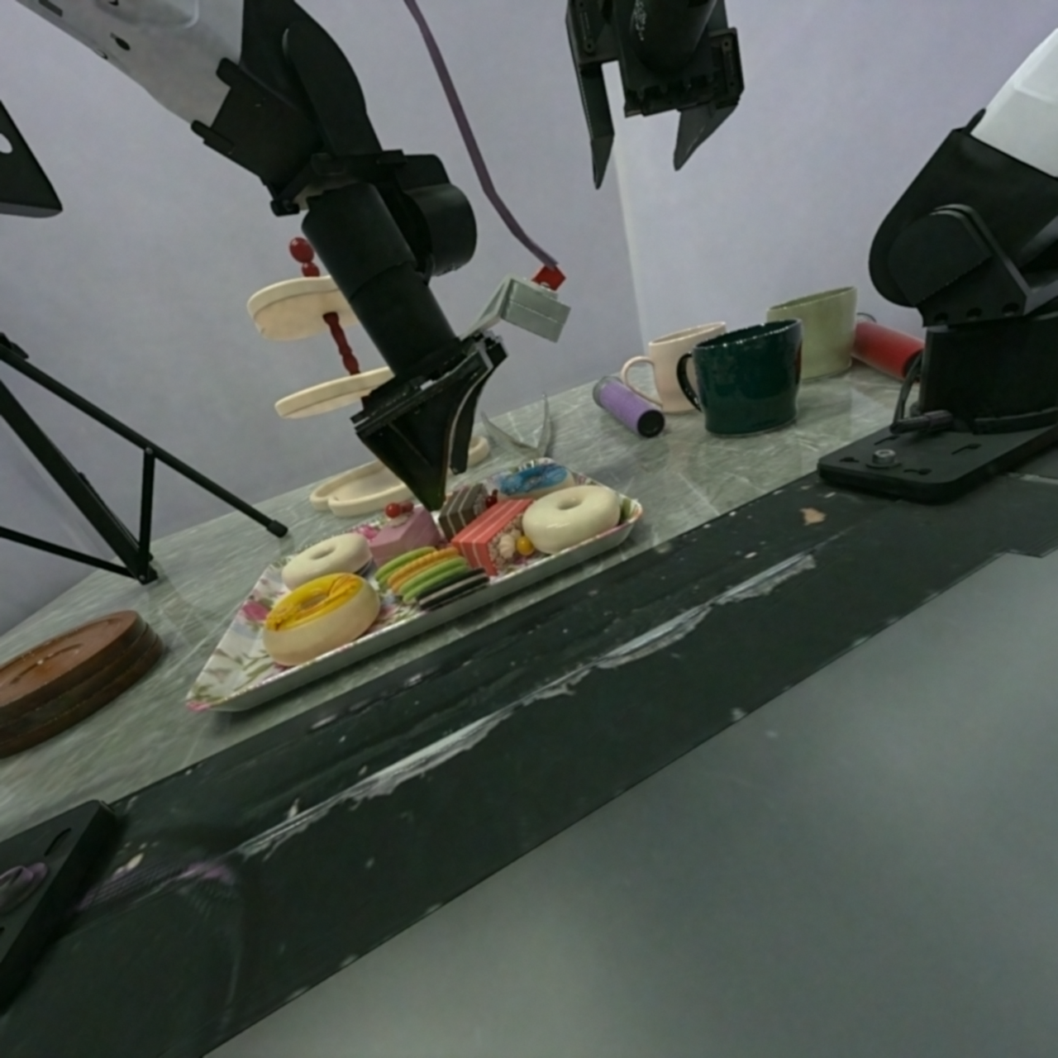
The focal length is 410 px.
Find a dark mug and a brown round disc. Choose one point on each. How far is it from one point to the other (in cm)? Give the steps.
Dark mug: at (768, 355), depth ≈ 34.6 cm
Brown round disc: at (97, 645), depth ≈ 30.0 cm
Difference in the image plane ≈ 56.8 cm
Depth difference = 34.6 - 30.0 = 4.6 cm
Straight-line distance = √(difference in the image plane² + depth difference²) = √(56.8² + 4.6²) = 57.0 cm
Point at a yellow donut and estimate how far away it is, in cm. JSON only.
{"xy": [335, 622], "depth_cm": 24.9}
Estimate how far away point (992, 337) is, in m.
0.220
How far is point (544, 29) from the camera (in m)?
0.755
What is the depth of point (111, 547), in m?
0.481
